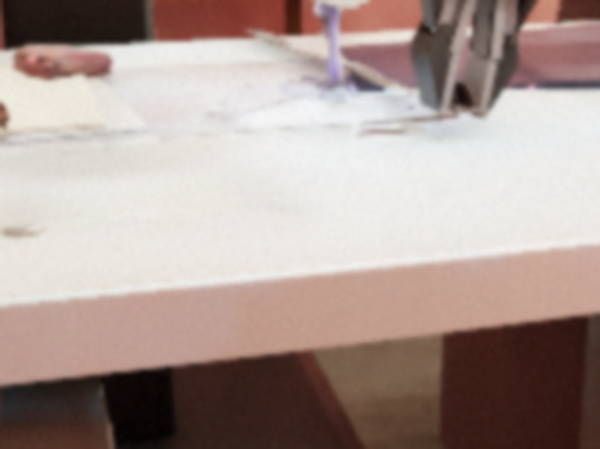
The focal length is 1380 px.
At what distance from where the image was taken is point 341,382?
2.20 m

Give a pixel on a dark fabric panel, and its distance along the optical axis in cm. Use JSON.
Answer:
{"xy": [568, 63], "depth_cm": 104.7}

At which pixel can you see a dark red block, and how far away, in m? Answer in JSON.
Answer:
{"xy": [54, 69], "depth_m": 0.998}

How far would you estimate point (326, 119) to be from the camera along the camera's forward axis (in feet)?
3.04

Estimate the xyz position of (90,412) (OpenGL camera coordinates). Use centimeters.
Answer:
(-11.5, -10.4, -77.8)

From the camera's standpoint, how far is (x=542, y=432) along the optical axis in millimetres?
1601

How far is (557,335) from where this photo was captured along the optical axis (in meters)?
1.53

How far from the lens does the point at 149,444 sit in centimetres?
159.3

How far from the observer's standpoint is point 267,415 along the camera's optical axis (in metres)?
1.65

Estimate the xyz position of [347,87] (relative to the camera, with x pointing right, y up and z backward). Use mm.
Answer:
(35, 100, -1006)

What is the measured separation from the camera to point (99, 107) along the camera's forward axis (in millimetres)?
939

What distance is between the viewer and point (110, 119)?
91.8 centimetres
